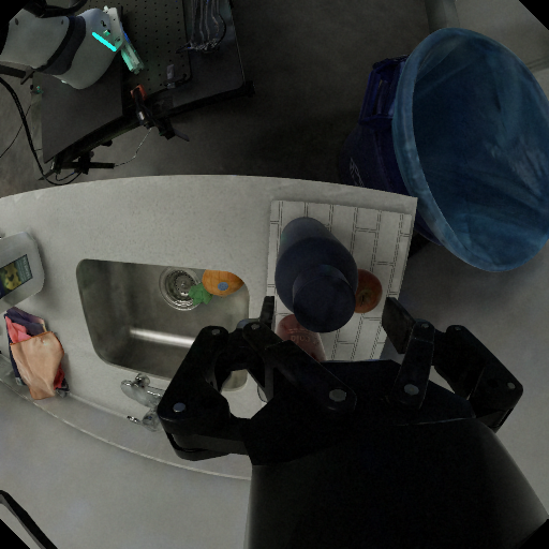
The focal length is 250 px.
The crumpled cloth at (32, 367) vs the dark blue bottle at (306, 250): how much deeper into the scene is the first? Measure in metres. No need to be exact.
Around 0.25 m.
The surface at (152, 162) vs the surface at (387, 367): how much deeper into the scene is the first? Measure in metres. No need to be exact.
Around 1.06 m.
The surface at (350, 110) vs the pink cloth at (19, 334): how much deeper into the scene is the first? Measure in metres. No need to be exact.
Around 0.57 m.
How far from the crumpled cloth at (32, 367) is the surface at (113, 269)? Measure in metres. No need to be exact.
Around 0.39 m.
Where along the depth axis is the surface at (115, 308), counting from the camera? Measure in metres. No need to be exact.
Around 0.59 m.
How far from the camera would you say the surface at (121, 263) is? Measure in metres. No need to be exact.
Around 0.57 m.
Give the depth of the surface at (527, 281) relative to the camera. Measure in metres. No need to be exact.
Around 0.48 m.
